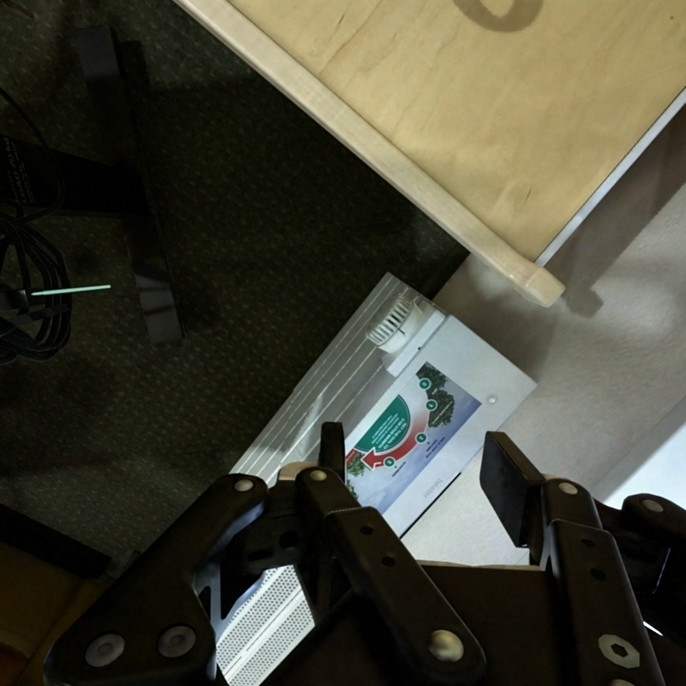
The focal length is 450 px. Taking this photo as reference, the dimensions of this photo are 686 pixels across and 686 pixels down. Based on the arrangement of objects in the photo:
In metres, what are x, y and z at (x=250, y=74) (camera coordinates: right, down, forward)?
(-0.188, -0.543, 0.913)

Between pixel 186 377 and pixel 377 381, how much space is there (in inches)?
27.61

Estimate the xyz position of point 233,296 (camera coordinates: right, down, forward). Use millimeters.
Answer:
(-248, -106, 1023)

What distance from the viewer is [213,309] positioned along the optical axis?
1.029 meters

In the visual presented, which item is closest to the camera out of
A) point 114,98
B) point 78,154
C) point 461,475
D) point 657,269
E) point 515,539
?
point 515,539

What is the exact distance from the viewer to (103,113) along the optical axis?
0.862 metres

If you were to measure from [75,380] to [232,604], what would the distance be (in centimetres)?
113.2

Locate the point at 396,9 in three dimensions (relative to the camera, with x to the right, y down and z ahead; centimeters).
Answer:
(3.5, -21.8, 29.5)

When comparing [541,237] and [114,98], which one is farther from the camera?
[114,98]

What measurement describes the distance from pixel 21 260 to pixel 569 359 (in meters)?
0.515

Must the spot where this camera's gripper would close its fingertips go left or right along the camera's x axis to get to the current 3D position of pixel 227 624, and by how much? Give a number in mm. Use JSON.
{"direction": "left", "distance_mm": 51}

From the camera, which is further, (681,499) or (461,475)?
(461,475)

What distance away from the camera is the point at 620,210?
534mm

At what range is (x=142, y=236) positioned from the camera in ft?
3.014

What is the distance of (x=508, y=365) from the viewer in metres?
0.452

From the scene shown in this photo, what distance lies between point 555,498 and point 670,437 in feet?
0.800

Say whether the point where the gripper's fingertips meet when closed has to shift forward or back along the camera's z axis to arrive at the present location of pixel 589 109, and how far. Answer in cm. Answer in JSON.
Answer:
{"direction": "forward", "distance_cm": 14.8}

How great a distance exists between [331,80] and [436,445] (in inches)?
13.59

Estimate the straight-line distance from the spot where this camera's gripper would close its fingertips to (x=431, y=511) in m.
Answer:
0.357

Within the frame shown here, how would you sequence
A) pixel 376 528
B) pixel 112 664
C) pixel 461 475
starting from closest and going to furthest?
pixel 112 664 → pixel 376 528 → pixel 461 475

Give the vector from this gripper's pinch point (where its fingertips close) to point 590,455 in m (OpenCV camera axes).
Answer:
(0.168, 0.050, 0.187)

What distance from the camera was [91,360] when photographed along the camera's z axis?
3.445 ft

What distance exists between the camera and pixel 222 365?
1063 millimetres

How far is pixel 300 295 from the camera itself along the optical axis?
1028mm

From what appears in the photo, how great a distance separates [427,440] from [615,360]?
18.9 centimetres

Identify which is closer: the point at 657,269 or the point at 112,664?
the point at 112,664

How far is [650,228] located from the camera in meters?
0.464
